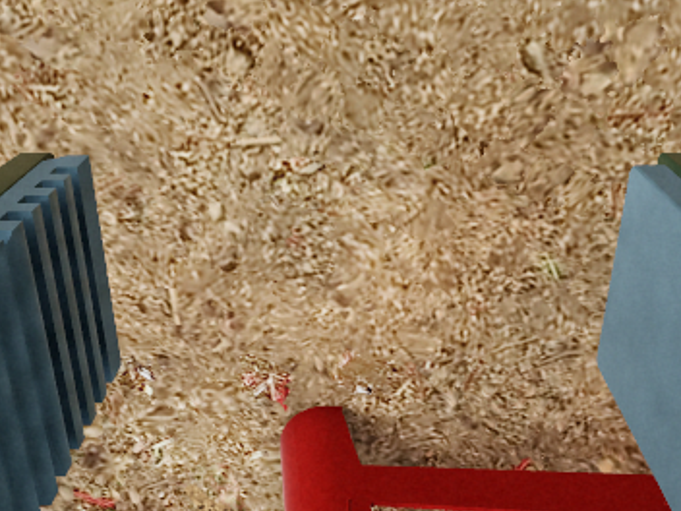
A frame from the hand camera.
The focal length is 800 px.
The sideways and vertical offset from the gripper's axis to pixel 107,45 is 12.0 cm to the left and 3.0 cm down.
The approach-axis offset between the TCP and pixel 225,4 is 32.8 cm.
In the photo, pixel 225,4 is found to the left of the gripper.
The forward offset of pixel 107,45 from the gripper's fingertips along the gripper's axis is 32.9 cm.
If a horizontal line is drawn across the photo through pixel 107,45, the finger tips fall below it.
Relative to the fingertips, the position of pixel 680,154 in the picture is higher.
